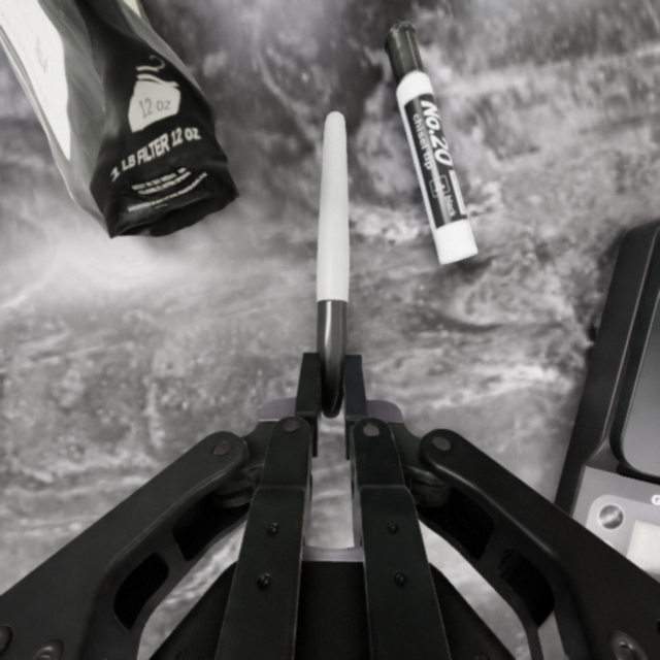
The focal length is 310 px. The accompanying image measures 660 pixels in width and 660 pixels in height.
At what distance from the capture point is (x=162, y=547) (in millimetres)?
72

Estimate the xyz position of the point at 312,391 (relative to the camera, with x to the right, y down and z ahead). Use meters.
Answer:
(-0.006, 0.021, 0.109)

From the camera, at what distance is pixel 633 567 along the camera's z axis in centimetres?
6.1

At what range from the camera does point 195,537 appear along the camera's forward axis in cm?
8.7

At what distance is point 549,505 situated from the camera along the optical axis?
0.234 feet

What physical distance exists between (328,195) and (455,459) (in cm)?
11.2

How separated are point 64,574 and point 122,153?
12.4 centimetres

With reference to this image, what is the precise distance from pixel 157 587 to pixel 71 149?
140 millimetres

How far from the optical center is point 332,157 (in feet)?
0.45

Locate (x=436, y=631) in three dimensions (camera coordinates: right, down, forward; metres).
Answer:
(0.017, 0.048, 0.050)

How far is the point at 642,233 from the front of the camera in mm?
158

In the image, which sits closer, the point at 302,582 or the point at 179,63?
the point at 302,582

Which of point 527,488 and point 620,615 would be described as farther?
point 527,488

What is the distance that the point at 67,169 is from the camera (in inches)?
4.74

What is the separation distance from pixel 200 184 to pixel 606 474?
0.25 metres

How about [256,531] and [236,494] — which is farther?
[236,494]

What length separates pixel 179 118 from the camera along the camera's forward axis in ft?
0.38
